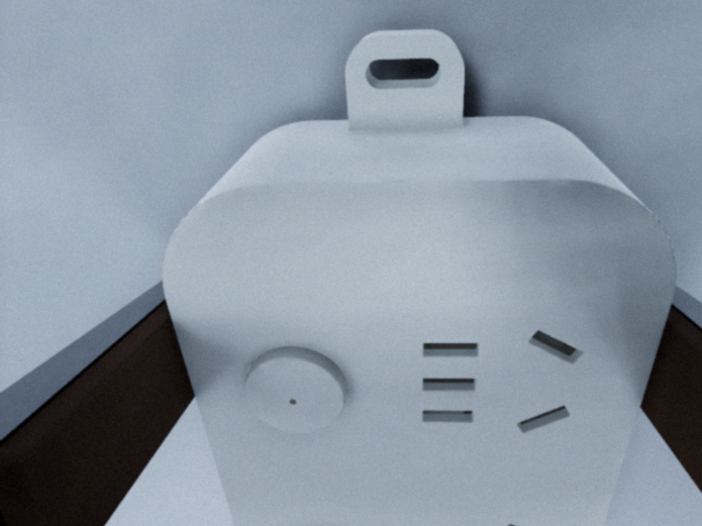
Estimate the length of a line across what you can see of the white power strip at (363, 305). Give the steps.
Physical size ≈ 6.6 cm
Opposite edges: (167, 305), (670, 305)
Apparent size = 670 - 167 = 503 px
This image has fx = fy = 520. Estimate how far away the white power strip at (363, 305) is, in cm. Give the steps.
Depth = focal length × physical size / apparent size = 520 × 6.6 / 503 = 6.8 cm
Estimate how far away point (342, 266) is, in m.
0.065
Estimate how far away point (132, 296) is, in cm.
11.4
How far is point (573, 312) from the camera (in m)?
0.068
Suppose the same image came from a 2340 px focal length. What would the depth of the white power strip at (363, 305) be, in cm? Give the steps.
Depth = focal length × physical size / apparent size = 2340 × 6.6 / 503 = 30.7 cm
